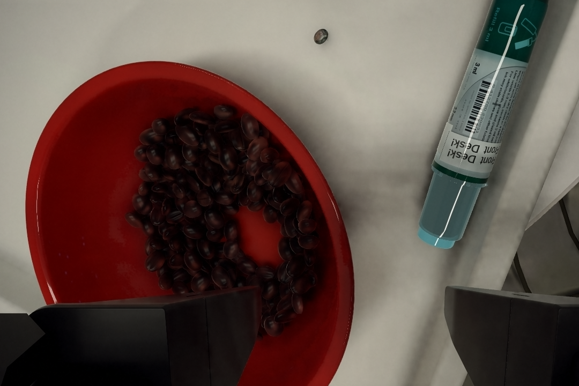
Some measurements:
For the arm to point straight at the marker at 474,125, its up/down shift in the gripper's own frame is 5 centimeters up.
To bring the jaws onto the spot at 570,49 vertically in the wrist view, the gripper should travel 8 centimeters up.
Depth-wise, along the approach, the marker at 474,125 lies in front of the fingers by 3 centimeters.
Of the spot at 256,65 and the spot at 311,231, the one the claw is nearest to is the spot at 311,231.
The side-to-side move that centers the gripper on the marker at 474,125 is 5 centimeters to the right.
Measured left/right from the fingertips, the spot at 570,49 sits 7 centimeters to the right.
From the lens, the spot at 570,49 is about 17 centimeters away.
